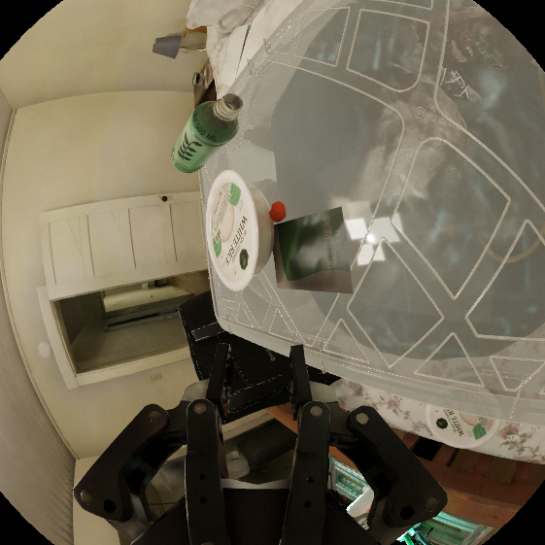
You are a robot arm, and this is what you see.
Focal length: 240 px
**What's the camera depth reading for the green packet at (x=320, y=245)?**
187 millimetres

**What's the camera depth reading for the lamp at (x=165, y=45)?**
924 millimetres

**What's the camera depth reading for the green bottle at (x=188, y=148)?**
288 millimetres

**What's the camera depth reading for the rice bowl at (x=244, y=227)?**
235 millimetres

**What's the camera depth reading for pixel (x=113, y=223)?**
1582 millimetres

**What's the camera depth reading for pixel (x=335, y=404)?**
90 millimetres

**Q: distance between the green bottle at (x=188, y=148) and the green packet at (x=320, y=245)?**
241 millimetres

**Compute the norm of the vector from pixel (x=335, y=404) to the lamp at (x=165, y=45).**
1905 millimetres

